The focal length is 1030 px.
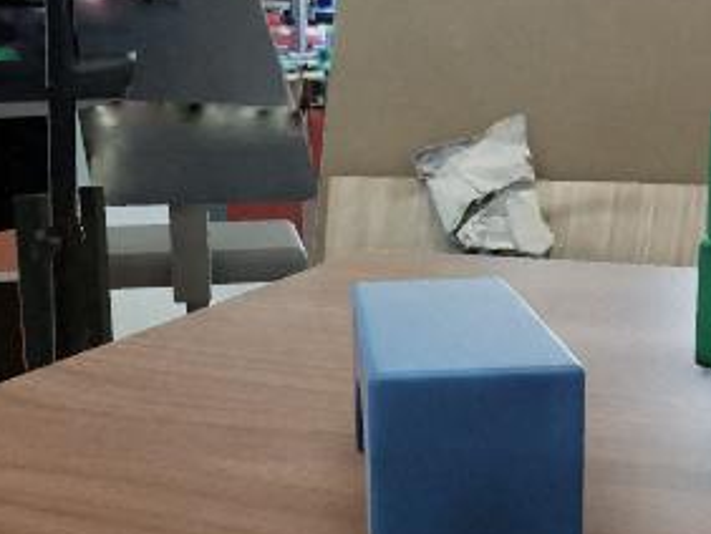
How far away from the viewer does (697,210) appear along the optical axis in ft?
1.207

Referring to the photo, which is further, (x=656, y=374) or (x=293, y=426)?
(x=656, y=374)

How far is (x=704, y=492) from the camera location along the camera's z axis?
164mm

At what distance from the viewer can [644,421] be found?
0.198 meters

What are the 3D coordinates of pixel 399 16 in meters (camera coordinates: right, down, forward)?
(0.018, -0.104, 0.427)

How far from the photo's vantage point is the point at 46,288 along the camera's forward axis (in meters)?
1.276

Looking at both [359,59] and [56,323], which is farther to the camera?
[56,323]

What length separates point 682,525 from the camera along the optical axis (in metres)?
0.153

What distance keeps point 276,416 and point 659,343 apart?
0.103 m

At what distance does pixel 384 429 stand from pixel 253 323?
15.8 centimetres

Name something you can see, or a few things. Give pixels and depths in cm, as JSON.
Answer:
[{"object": "blue arch block", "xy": [475, 479], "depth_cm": 13.4}, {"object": "crumpled wrapper", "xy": [462, 200], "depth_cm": 40.2}]

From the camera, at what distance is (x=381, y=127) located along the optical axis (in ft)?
1.405

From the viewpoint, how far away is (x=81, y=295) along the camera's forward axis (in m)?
1.189

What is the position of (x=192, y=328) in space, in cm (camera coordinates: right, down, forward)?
(-4.3, 1.7, 28.4)

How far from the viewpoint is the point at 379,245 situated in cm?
41.9

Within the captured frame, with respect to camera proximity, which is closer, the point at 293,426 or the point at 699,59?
the point at 293,426

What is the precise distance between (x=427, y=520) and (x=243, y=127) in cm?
186.0

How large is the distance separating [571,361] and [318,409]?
0.290 ft
